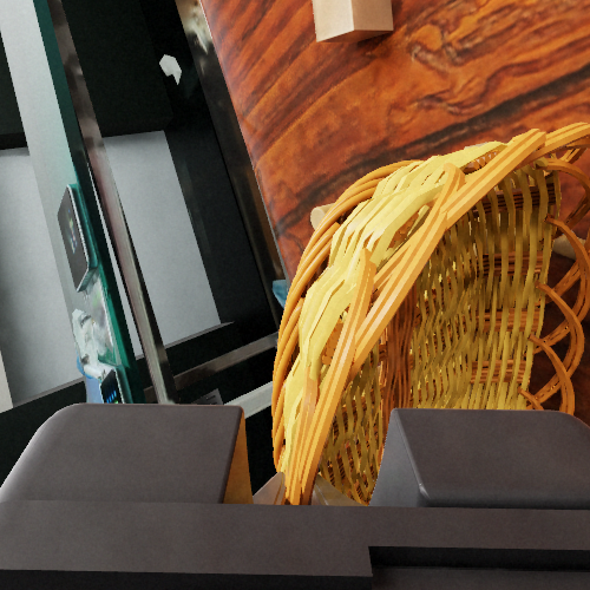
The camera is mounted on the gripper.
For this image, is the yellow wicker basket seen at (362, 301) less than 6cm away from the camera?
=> No.
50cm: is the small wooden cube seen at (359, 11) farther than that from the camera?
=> No.
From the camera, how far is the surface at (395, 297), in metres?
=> I'd estimate 0.095m.
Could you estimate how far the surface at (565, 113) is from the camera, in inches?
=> Roughly 7.1in.
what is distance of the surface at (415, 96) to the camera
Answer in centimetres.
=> 23.2cm, roughly.
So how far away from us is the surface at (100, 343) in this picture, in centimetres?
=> 110.5cm or so.
